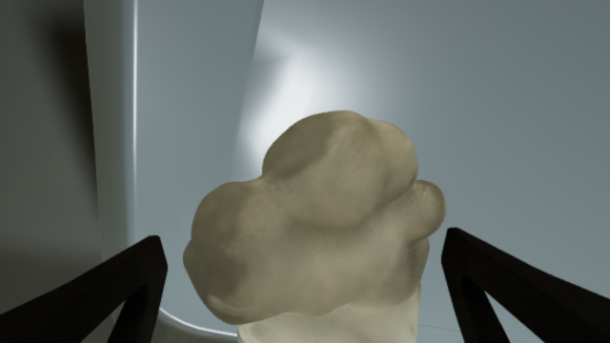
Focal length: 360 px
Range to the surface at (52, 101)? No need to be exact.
10 cm
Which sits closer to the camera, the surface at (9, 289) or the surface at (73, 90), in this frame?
the surface at (73, 90)
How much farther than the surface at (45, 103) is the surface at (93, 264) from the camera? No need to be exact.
3 cm
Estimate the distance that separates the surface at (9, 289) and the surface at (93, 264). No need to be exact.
4 cm
